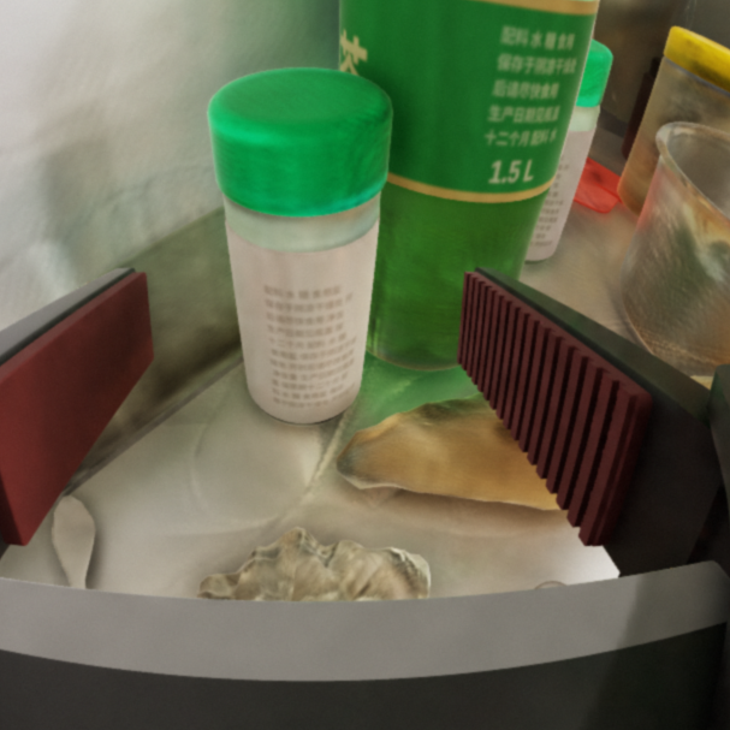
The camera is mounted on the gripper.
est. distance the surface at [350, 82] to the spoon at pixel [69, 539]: 22.8 centimetres
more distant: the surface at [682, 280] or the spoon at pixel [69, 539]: the surface at [682, 280]
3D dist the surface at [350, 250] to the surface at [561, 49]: 10.7 centimetres
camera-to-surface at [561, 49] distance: 15.8 centimetres
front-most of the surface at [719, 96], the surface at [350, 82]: the surface at [350, 82]
